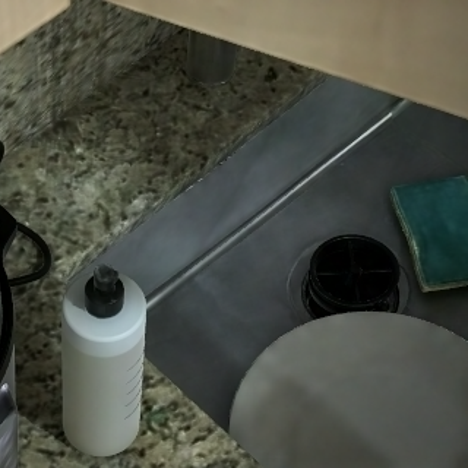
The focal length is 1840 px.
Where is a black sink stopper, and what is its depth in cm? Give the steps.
Pixel: (354, 281)
Opposite edges: (307, 277), (400, 269)
Size in pixels = √((400 - 307)² + (277 - 269)²) = 93 px
Physical size ≈ 8.6 cm
Distance from the camera = focal length · physical size / size in pixels = 1840 · 8.6 / 93 = 170.2 cm
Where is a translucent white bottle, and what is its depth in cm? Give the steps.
Pixel: (113, 419)
Opposite edges: (61, 364), (142, 364)
Size in pixels = 142 - 61 = 81 px
Physical size ≈ 6.0 cm
Distance from the camera = focal length · physical size / size in pixels = 1840 · 6.0 / 81 = 136.3 cm
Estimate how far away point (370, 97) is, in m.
1.780
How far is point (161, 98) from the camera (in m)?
1.643
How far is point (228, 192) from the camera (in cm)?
167.6
